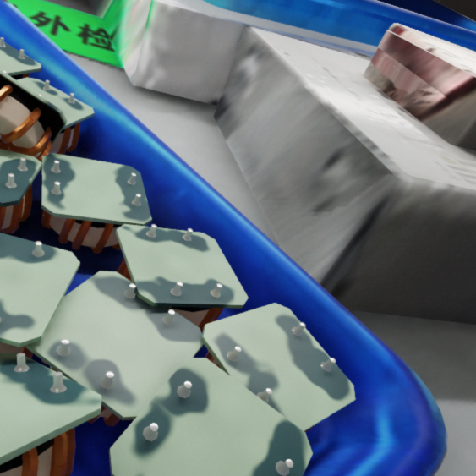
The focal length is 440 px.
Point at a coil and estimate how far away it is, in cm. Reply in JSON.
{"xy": [70, 183], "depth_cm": 15.1}
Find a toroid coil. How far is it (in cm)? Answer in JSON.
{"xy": [204, 444], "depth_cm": 9.5}
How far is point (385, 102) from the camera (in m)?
0.204
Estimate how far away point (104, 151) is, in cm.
19.2
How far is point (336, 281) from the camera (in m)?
0.168
